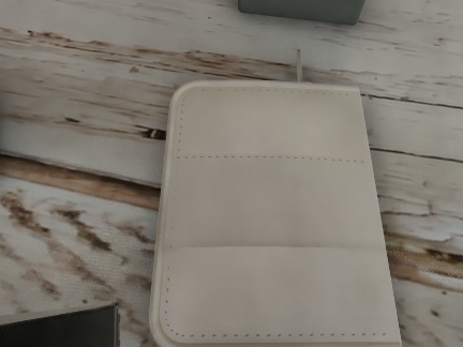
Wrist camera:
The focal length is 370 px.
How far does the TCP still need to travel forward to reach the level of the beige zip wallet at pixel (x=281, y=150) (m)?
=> 0.057 metres
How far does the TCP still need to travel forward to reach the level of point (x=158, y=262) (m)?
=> 0.035 metres
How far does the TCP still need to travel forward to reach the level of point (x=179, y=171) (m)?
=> 0.052 metres
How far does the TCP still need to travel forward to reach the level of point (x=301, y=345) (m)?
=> 0.023 metres
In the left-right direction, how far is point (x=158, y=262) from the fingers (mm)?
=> 45 millimetres left
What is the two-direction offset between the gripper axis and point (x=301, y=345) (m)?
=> 0.005 metres right and 0.020 metres down
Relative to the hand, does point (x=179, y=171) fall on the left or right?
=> left
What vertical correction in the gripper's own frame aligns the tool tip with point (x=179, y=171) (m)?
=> 0.035 metres up
